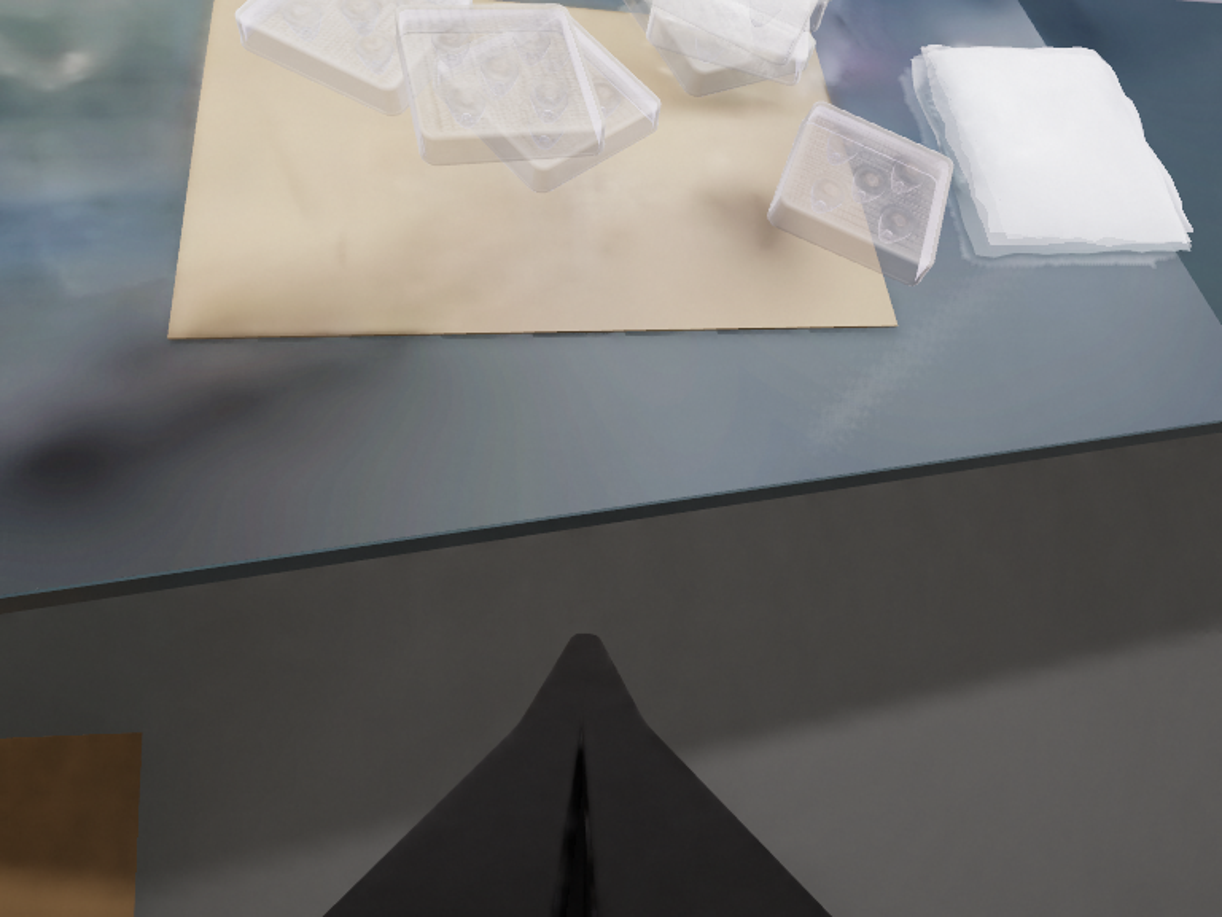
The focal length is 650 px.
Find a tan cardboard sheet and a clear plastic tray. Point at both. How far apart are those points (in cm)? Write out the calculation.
Tan cardboard sheet: pixel (303, 239), depth ≈ 33.5 cm
Clear plastic tray: pixel (490, 110), depth ≈ 34.4 cm
Gap in the image plane ≈ 12.0 cm
Depth gap = 34.4 - 33.5 = 0.9 cm
Straight-line distance = sqrt(gap in the image plane^2 + depth gap^2) = sqrt(12.0^2 + 0.9^2) = 12.0 cm
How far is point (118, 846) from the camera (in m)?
0.779
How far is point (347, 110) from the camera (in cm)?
37.0
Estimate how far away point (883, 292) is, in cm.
39.1
